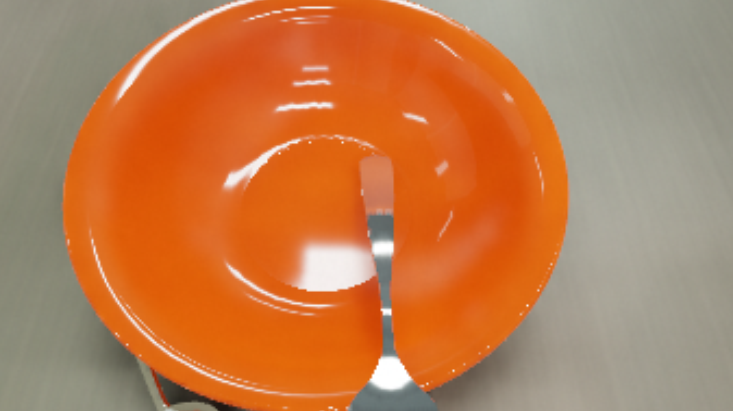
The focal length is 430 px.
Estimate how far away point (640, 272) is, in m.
0.190
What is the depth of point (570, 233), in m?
0.199
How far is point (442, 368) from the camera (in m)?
0.119
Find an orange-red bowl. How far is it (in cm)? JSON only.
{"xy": [266, 148], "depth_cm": 20.5}
